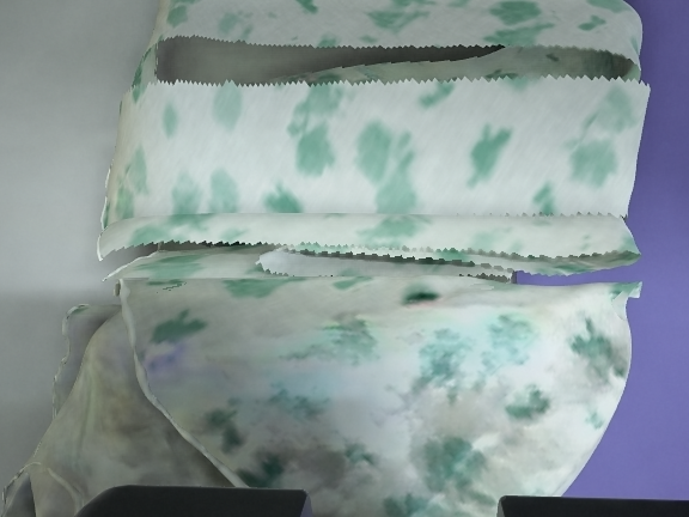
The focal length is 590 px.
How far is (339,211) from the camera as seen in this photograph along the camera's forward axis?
15.6cm

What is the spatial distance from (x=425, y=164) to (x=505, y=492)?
0.08m

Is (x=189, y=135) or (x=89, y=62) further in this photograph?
(x=89, y=62)

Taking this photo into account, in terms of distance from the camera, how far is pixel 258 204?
0.514 ft

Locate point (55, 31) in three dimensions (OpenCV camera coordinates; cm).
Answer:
(-10.2, -8.0, 21.3)

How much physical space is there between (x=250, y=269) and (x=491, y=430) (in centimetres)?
7.2

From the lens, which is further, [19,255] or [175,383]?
[19,255]

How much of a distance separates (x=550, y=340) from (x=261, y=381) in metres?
0.06

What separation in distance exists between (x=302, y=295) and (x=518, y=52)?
11.2 cm

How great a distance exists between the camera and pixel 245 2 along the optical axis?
0.577ft

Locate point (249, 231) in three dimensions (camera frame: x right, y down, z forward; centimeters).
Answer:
(-2.4, -0.7, 15.0)

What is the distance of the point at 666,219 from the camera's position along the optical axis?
198 millimetres

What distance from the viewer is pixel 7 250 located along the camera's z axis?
22.7 cm

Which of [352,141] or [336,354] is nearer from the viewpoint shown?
[336,354]

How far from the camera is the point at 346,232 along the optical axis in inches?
5.83

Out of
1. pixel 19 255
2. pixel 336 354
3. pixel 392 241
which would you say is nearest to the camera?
pixel 336 354

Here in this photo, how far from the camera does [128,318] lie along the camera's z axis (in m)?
0.13

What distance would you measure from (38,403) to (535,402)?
0.641 ft

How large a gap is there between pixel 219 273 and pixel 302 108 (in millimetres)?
48

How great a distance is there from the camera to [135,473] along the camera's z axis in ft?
0.41

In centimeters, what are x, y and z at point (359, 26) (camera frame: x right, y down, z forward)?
(0.4, -6.7, 16.9)

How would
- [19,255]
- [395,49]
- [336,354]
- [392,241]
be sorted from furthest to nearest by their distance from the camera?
1. [19,255]
2. [395,49]
3. [392,241]
4. [336,354]

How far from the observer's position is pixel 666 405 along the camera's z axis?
8.16 inches
